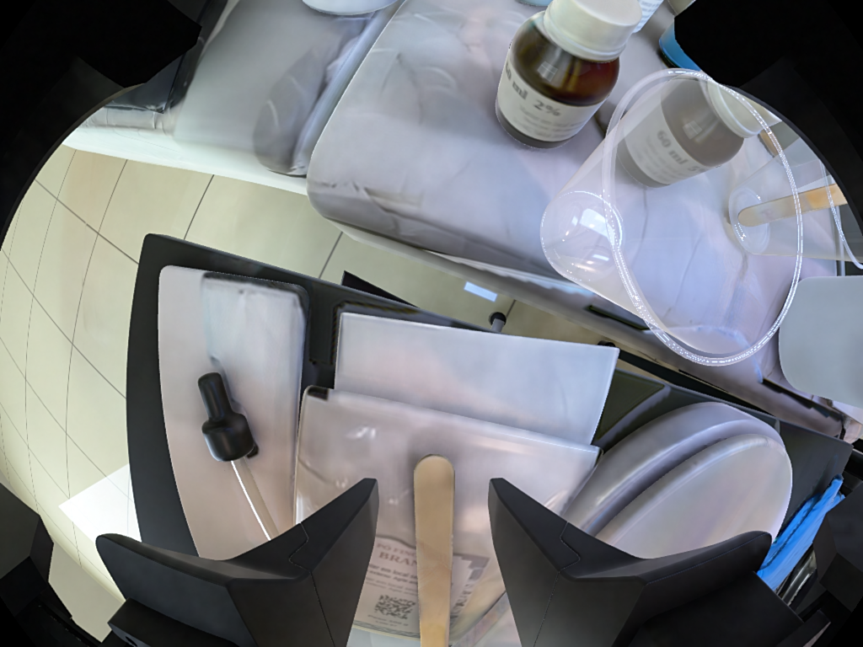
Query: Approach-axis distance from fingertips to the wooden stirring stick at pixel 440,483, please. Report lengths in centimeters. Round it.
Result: About 1 cm along the axis.
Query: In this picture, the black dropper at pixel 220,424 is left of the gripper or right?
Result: The black dropper at pixel 220,424? left.
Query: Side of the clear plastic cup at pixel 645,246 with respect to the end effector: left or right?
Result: Pretty sure it's right.
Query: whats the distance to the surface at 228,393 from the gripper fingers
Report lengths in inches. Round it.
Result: It's 4 in.
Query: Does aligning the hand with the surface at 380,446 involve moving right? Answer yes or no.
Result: no
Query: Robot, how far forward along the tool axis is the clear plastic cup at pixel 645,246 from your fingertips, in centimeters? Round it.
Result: Roughly 4 cm ahead of the tips.
